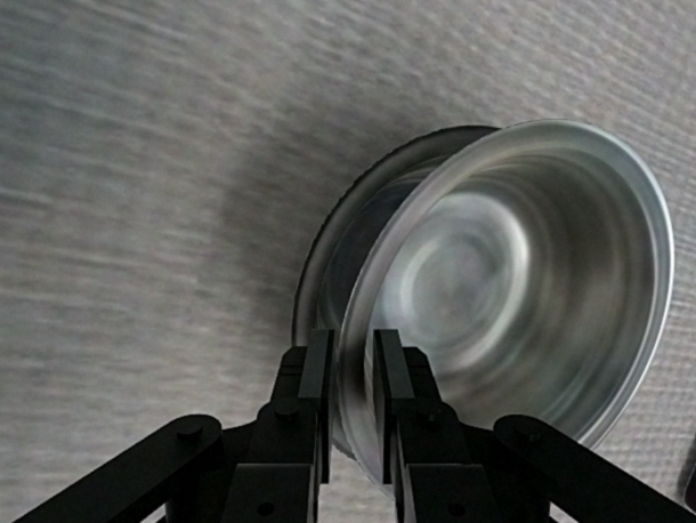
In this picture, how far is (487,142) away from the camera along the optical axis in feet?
0.454

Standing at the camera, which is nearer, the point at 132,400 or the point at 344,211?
the point at 344,211

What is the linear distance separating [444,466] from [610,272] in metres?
0.142

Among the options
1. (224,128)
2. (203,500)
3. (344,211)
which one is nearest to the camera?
(203,500)

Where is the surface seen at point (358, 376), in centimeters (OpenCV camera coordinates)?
(0.3, 3.1, 14.4)

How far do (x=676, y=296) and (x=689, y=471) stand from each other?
14.1 cm

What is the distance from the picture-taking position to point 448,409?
10.9 centimetres

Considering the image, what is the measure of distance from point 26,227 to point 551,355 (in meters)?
0.198

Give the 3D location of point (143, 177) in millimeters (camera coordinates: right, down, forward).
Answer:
(-71, -30, 177)

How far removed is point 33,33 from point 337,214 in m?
0.108

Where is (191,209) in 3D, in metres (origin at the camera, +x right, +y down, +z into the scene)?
(-0.057, -0.019, 0.186)

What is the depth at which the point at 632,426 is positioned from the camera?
0.333 m

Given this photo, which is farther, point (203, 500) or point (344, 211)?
point (344, 211)

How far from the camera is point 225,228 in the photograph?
193mm

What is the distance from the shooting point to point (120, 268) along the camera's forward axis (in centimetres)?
18.1

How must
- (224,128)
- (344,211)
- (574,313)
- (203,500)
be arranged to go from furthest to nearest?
(574,313), (224,128), (344,211), (203,500)

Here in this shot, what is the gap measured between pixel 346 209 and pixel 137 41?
0.089 m

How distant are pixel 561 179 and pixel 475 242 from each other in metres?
0.041

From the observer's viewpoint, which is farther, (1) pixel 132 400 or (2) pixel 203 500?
(1) pixel 132 400

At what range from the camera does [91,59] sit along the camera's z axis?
0.528 ft

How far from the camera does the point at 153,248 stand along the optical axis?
7.25 inches

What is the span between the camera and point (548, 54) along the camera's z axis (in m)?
0.234

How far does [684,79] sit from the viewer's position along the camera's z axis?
0.906 feet
